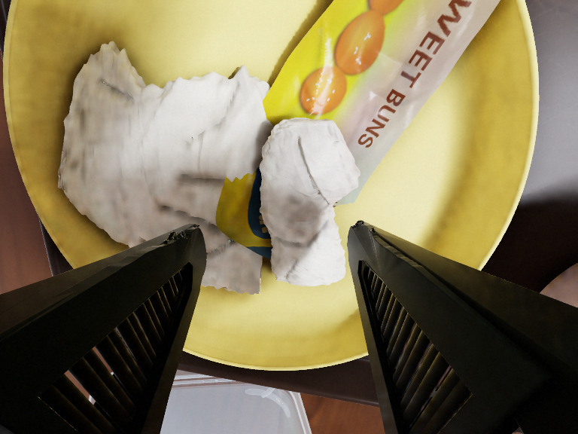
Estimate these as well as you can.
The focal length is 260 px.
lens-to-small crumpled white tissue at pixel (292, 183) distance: 3.7 inches
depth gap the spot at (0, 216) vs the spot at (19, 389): 4.6 inches
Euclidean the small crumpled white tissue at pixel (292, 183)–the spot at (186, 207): 1.9 inches
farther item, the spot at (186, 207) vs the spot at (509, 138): The spot at (186, 207)
